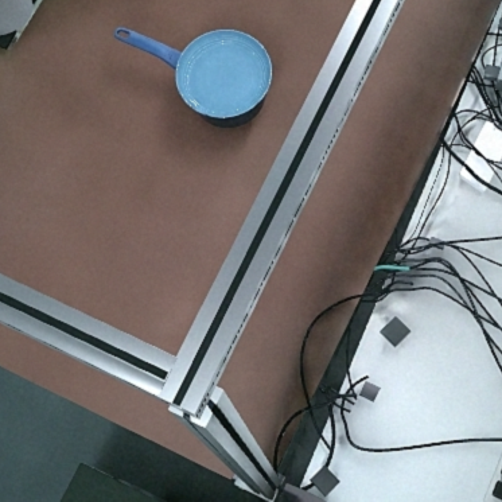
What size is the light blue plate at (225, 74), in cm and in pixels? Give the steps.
Physical size ≈ 19.5 cm
Edges: (191, 106), (257, 40)
Size in the image = √((257 − 191)² + (106 − 40)²) = 93 px
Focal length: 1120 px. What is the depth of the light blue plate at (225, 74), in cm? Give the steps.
Depth = focal length × physical size / size in the image = 1120 × 19.5 / 93 = 234.8 cm
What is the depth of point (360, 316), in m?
2.29
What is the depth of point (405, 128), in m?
2.35
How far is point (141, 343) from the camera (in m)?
1.05
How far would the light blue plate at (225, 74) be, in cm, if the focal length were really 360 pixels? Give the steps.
Depth = focal length × physical size / size in the image = 360 × 19.5 / 93 = 75.5 cm
